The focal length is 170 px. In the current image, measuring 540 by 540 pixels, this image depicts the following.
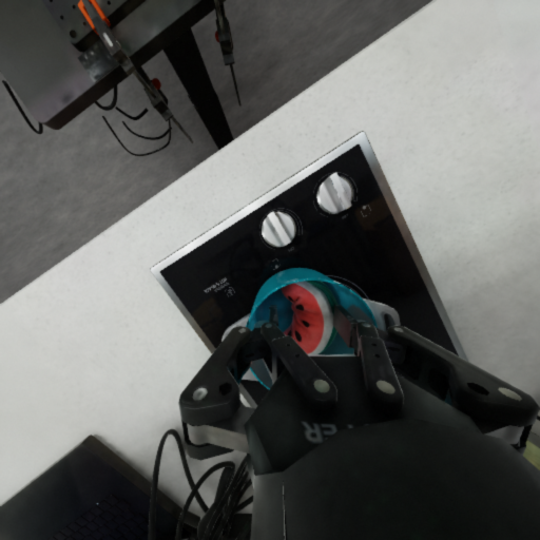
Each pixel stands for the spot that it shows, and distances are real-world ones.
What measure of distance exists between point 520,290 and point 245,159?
390 millimetres

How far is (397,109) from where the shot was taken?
0.184 meters

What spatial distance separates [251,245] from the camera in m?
0.206

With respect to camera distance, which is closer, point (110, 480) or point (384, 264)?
point (384, 264)

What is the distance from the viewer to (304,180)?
7.61 inches

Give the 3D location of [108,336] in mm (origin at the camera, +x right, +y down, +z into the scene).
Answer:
(-227, 94, 234)

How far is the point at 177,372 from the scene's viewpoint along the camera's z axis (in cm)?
24.4

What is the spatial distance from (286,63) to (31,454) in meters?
1.629

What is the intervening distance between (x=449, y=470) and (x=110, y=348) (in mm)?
340

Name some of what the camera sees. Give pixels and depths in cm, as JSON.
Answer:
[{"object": "coiled black power cable", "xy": [218, 508], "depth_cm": 19.1}, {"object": "stove knob", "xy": [329, 200], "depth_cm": 19.1}]

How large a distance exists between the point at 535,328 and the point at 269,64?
4.681 ft

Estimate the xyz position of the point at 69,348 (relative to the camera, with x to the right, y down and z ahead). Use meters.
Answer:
(-0.285, 0.112, 0.238)

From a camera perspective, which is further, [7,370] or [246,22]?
[246,22]

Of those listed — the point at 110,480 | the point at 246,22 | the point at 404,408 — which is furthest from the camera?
the point at 246,22

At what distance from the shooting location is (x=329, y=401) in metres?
0.061

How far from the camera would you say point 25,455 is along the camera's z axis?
0.272 m

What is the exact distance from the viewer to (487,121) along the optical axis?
0.186 metres

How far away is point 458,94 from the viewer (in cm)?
18.2
